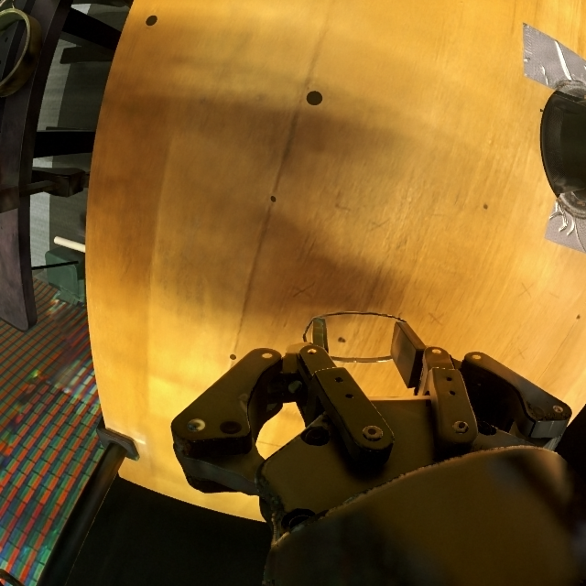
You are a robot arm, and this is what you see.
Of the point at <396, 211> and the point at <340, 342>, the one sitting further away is the point at <340, 342>.
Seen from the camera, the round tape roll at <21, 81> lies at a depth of 14.6 centimeters.
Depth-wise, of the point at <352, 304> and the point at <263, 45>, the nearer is the point at <263, 45>.
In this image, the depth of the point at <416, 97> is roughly 15.0 centimeters.
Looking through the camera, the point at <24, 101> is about 16.3 centimeters away.
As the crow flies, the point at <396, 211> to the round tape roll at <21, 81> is 34.5 centimeters.
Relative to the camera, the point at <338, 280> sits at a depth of 20.5 centimeters.
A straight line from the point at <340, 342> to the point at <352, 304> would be 3.3 centimeters long.
